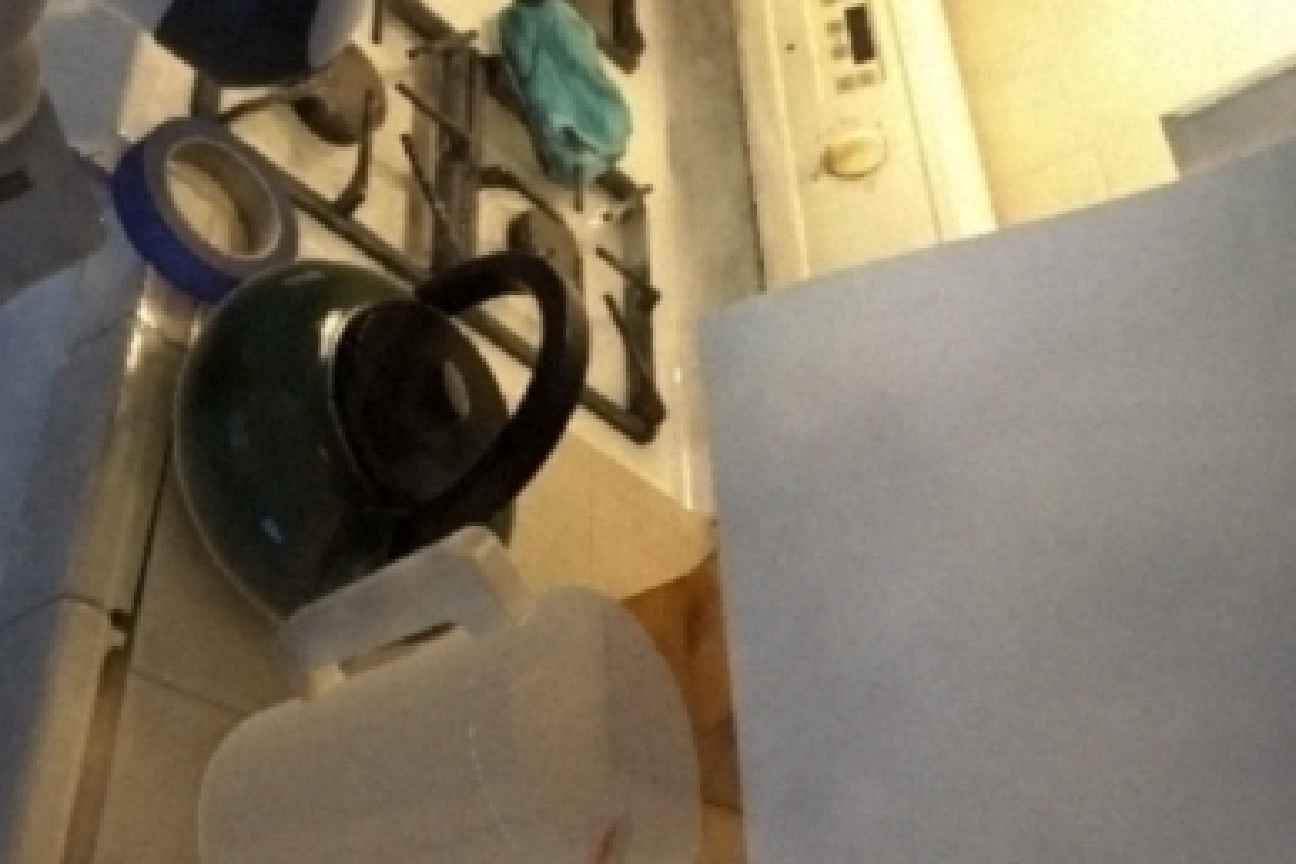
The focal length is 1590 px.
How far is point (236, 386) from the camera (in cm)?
76.9
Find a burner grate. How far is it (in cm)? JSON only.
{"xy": [443, 222], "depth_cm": 107.1}
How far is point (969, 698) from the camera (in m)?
0.722
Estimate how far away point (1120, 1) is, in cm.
134.7
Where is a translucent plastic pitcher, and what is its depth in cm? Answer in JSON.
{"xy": [420, 808], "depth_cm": 64.5}
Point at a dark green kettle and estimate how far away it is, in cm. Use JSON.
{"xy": [236, 403], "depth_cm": 76.5}
